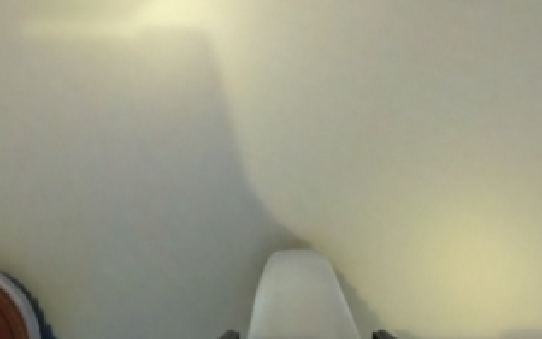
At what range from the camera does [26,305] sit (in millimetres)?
182

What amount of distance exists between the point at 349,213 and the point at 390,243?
17mm

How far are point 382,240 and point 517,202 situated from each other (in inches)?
1.87

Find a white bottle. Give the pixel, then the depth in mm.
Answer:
(289, 310), 113 mm

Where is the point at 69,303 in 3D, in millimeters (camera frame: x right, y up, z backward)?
(-67, -44, -188)

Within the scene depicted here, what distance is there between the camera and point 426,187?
18.3 centimetres

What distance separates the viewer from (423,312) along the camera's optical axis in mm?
185

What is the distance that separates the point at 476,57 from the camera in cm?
18.0

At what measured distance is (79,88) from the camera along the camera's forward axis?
184 mm

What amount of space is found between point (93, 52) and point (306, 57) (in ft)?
0.239

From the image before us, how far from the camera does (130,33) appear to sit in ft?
0.601

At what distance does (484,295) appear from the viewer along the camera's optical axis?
184 millimetres

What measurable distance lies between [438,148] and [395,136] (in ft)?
0.049

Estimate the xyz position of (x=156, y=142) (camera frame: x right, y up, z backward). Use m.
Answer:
(-0.038, 0.009, -0.185)

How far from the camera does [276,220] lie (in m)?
0.185
